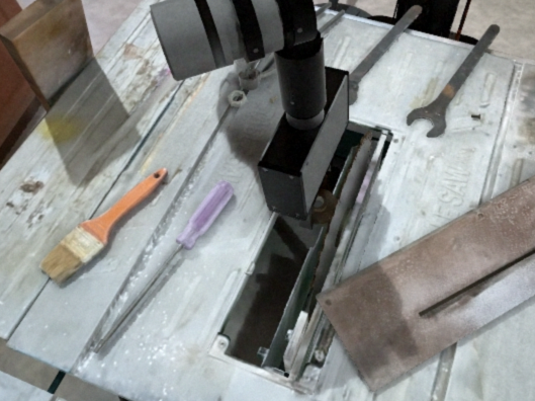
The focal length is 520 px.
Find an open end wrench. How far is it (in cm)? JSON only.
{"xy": [353, 95], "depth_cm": 73.3}
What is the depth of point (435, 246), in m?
0.608
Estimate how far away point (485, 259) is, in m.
0.597
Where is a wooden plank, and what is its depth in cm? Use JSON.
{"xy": [59, 17], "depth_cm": 60.5}
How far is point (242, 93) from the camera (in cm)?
73.1
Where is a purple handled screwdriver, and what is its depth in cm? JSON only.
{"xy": [203, 212], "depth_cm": 61.5}
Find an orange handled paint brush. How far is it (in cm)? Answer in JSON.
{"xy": [64, 255], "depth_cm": 60.1}
